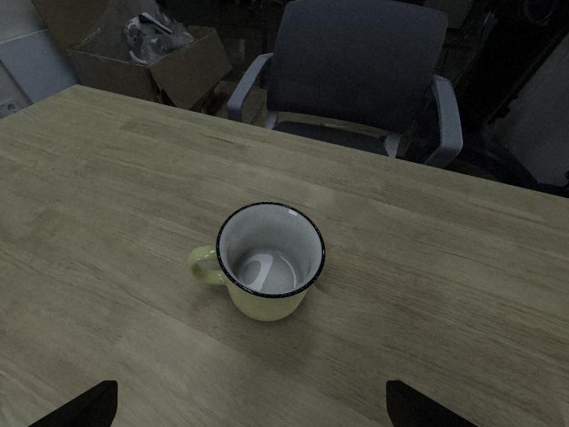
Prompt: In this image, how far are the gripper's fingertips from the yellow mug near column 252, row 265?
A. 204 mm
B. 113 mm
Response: A. 204 mm

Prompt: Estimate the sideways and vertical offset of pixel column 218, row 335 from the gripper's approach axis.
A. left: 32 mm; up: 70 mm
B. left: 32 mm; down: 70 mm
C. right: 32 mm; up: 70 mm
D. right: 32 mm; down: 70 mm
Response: B. left: 32 mm; down: 70 mm

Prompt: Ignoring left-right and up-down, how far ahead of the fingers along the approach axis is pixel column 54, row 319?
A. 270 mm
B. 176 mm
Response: B. 176 mm

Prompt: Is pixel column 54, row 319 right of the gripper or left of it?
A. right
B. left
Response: B. left

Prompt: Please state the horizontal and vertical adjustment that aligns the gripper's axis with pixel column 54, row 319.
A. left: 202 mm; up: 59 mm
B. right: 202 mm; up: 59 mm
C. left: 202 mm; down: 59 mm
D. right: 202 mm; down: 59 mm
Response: C. left: 202 mm; down: 59 mm

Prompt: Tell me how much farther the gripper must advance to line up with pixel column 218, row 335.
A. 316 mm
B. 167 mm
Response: B. 167 mm

